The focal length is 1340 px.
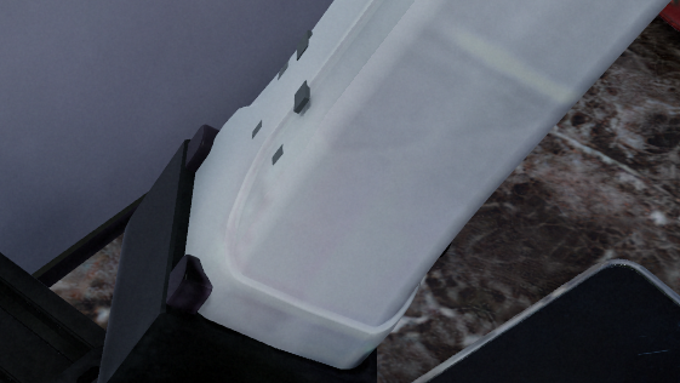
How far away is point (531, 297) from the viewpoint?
55.3 cm

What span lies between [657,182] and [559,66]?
31.4cm

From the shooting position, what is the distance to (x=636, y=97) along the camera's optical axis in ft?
2.092

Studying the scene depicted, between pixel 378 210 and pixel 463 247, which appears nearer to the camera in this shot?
pixel 378 210

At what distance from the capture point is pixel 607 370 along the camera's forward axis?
0.505m

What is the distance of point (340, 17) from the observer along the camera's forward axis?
31.5 centimetres

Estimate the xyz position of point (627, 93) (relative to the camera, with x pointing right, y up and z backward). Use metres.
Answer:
(0.139, 0.047, -0.640)

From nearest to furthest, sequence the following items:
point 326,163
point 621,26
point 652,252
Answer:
point 621,26 < point 326,163 < point 652,252

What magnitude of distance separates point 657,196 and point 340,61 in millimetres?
314

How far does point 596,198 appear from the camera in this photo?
0.591 metres

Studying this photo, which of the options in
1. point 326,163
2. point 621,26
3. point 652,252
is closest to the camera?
point 621,26

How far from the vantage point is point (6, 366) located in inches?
21.94

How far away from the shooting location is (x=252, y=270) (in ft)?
1.085

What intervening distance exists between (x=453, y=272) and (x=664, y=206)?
0.100 m

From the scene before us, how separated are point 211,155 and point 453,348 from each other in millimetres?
203

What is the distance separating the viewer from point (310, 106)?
315mm

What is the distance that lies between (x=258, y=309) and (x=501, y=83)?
87mm

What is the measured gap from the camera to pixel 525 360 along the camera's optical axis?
1.686ft

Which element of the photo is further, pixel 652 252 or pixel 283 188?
pixel 652 252

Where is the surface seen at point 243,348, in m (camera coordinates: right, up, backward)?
(-0.025, -0.040, -0.343)

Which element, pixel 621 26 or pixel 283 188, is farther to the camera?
pixel 283 188

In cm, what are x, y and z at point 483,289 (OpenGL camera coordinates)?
(6.0, -4.1, -55.9)

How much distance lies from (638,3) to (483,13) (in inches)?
1.32
